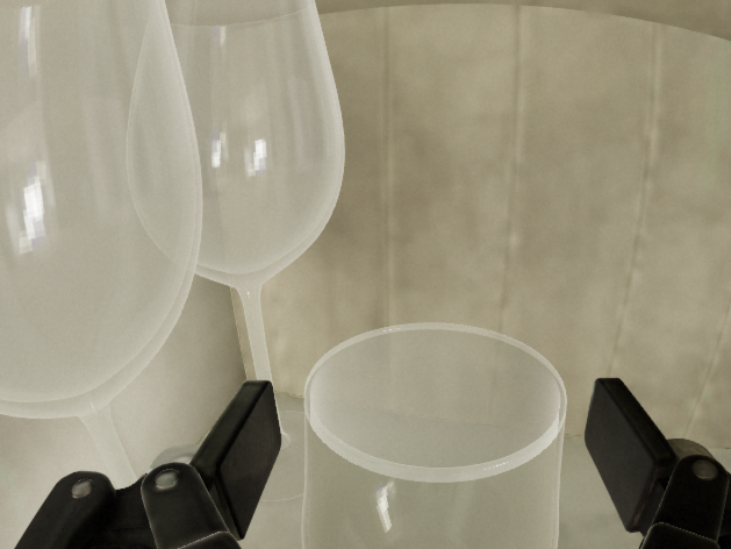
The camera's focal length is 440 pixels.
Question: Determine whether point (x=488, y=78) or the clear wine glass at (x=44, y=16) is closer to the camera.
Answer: Going with the clear wine glass at (x=44, y=16).

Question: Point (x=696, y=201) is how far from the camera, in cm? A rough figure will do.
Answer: 17 centimetres, roughly.

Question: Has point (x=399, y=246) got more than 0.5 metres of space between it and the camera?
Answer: no

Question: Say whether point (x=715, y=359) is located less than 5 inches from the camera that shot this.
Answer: no

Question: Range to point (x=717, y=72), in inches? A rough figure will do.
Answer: 6 inches, roughly.

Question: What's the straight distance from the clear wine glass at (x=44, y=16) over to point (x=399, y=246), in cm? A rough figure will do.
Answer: Around 19 centimetres, point to point.

